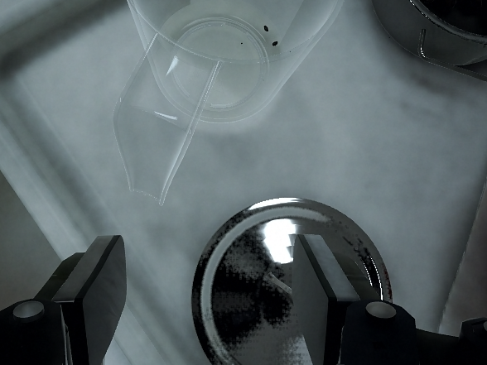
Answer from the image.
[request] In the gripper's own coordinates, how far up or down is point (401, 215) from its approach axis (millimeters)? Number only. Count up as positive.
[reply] -21
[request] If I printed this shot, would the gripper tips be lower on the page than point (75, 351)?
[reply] no
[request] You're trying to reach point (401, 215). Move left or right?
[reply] right
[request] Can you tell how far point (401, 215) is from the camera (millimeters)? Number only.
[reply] 229
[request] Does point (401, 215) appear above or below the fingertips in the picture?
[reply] above
